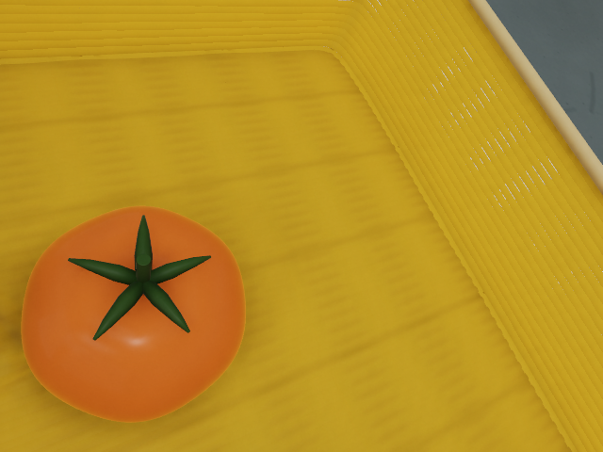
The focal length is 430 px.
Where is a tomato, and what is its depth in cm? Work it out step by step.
Pixel: (89, 298)
Opposite edges: (29, 278), (239, 348)
Size in the image = sqrt((239 - 29)^2 + (348 - 278)^2) = 221 px
Real size: about 6.0 cm
Distance = focal length * real size / size in the image = 430 * 6.0 / 221 = 11.7 cm
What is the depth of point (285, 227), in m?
0.198
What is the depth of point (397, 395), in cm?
17.7
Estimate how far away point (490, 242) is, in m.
0.214
